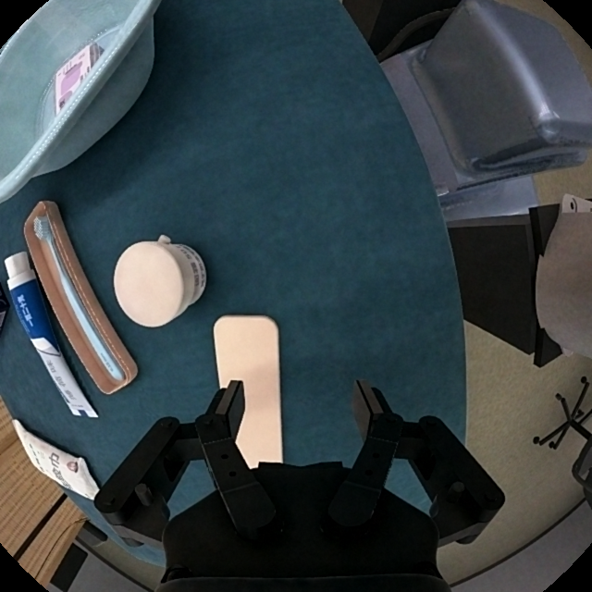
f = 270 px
| depth to the white soft package at (x=74, y=474) | 223 mm |
| Distance (the light blue toothbrush at (x=104, y=355), the white soft package at (x=74, y=474)) | 246 mm |
| the spot at pixel (x=66, y=358) camera depth | 213 mm |
| viewer distance to the spot at pixel (x=106, y=174) | 176 mm |
| the spot at pixel (x=106, y=174) distance from the spot at pixel (x=278, y=200) | 160 mm |
